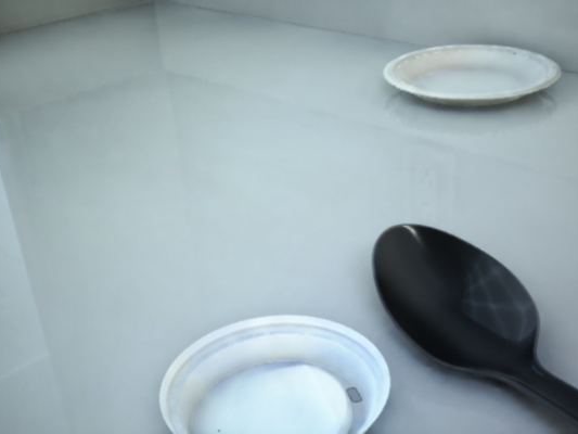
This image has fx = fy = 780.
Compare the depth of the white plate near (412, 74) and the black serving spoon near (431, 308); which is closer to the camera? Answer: the black serving spoon
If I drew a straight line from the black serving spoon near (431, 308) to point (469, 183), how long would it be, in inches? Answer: 6.3 inches
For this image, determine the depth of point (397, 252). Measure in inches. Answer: 15.5 inches
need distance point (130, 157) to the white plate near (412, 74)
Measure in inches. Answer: 10.9 inches
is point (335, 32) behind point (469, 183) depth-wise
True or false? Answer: true
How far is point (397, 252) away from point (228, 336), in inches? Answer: 3.9 inches
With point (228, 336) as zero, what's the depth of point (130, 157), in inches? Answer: 9.5 inches
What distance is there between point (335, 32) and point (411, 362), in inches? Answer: 24.1 inches
